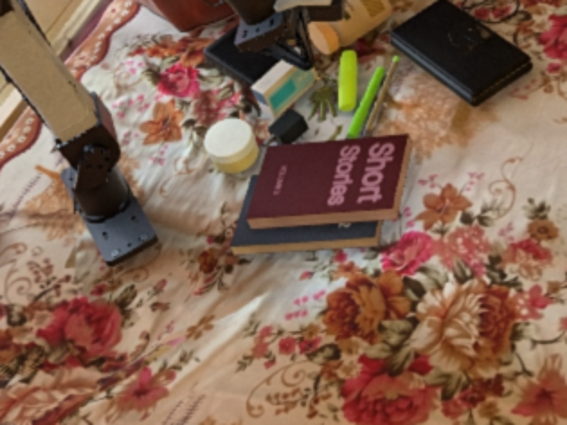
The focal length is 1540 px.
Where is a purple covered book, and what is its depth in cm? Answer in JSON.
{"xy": [326, 168], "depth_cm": 182.7}
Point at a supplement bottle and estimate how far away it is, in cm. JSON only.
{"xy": [373, 0], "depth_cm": 201.1}
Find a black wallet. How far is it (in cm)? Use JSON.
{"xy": [456, 45], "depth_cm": 191.6}
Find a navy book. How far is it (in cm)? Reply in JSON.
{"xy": [368, 229], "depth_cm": 175.8}
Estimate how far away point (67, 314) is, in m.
1.824
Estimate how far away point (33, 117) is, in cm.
209.6
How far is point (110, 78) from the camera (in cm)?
209.4
